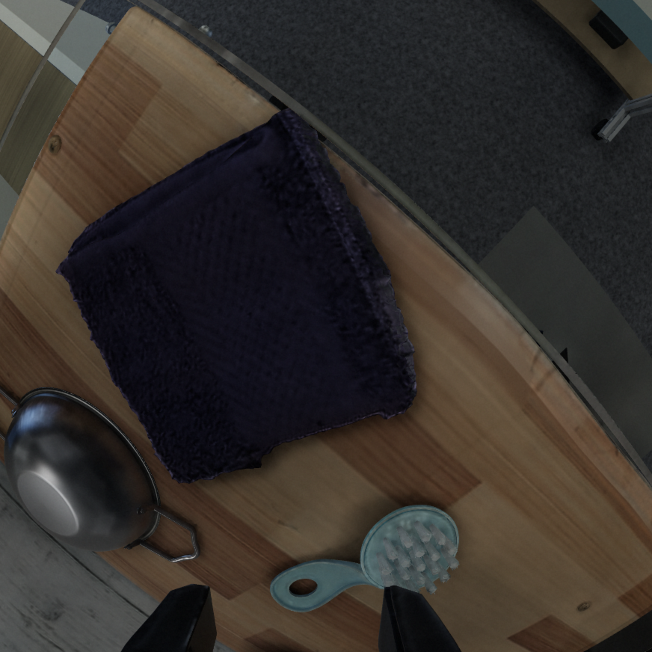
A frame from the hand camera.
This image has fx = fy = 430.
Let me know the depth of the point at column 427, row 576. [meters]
0.151 meters

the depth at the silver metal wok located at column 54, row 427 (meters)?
0.160 meters

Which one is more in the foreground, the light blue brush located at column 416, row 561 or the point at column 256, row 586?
the light blue brush located at column 416, row 561

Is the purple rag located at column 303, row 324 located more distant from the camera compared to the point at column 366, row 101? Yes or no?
no

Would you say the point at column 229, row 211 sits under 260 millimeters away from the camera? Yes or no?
yes

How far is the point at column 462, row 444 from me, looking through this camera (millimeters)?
150 millimeters

